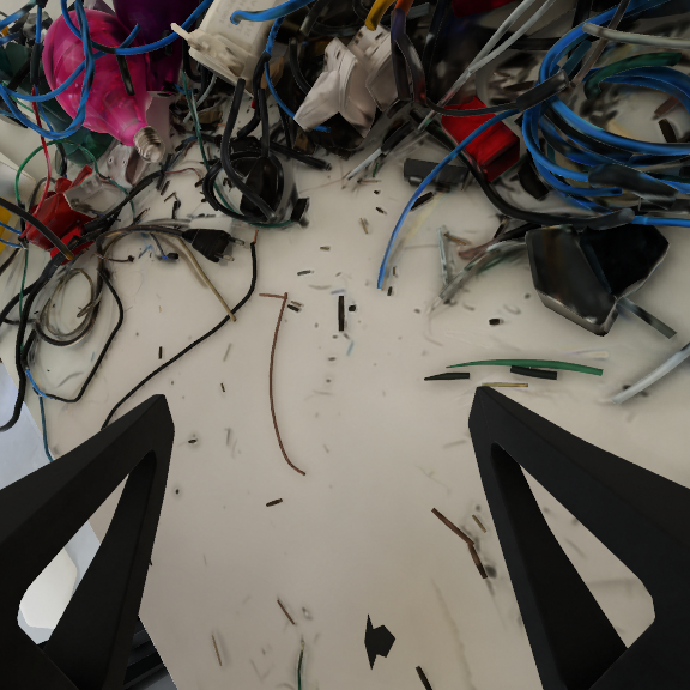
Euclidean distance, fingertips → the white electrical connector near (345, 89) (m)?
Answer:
0.210 metres.
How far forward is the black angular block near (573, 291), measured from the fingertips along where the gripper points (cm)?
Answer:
9.0 centimetres.
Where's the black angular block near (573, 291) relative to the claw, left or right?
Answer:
Right.
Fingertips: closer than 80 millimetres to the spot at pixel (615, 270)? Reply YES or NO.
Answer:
NO.
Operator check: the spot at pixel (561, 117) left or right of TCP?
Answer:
Right.
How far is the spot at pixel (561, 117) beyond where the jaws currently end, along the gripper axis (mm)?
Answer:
131 millimetres.
